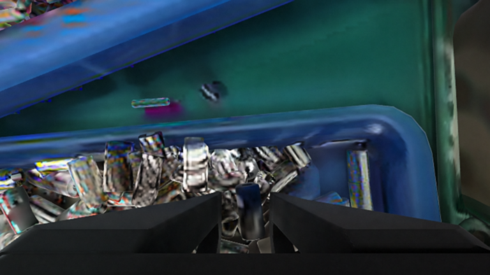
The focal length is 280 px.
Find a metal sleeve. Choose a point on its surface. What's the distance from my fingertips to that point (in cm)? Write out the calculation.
Where the fingertips would meet: at (245, 207), depth ~ 11.2 cm
Metal sleeve: at (246, 190), depth ~ 10.1 cm
Forward = object depth - fingertip depth = 10.1 - 11.2 = -1.1 cm
Right of the fingertips ~ 0.0 cm
Down from the fingertips ~ -0.9 cm
Total distance = sqrt(forward**2 + right**2 + down**2) = sqrt((-1.1)**2 + 0.0**2 + (-0.9)**2) = 1.4 cm
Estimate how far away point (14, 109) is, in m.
0.126
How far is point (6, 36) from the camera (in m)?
0.070
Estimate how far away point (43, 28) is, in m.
0.070
